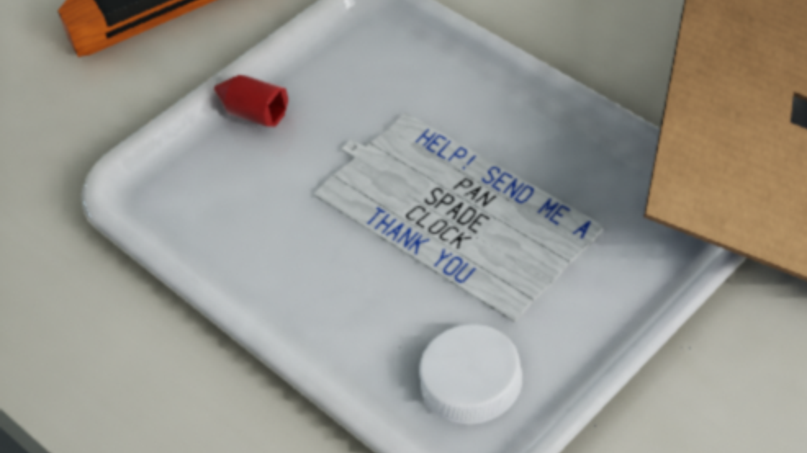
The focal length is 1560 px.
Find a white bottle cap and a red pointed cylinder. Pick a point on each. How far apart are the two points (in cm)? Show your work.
White bottle cap: pixel (477, 363), depth ≈ 60.9 cm
Red pointed cylinder: pixel (267, 102), depth ≈ 71.4 cm
Gap in the image plane ≈ 13.9 cm
Depth gap = 71.4 − 60.9 = 10.5 cm
Straight-line distance = √(gap in the image plane² + depth gap²) = √(13.9² + 10.5²) = 17.4 cm
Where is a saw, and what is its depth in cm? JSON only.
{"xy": [103, 20], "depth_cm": 76.9}
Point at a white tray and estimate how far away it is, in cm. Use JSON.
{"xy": [369, 64], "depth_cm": 75.4}
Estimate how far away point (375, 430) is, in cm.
59.1
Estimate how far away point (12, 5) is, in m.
0.81
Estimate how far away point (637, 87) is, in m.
0.74
